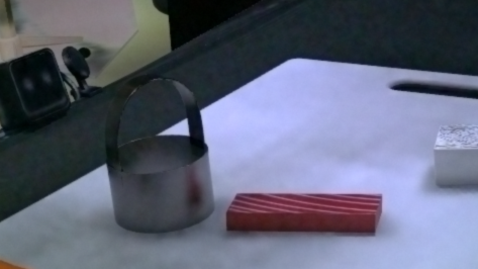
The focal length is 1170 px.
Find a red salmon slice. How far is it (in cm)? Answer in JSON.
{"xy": [288, 206], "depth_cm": 59.8}
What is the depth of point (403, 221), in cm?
59.5
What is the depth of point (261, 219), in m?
0.595
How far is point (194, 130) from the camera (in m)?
0.633
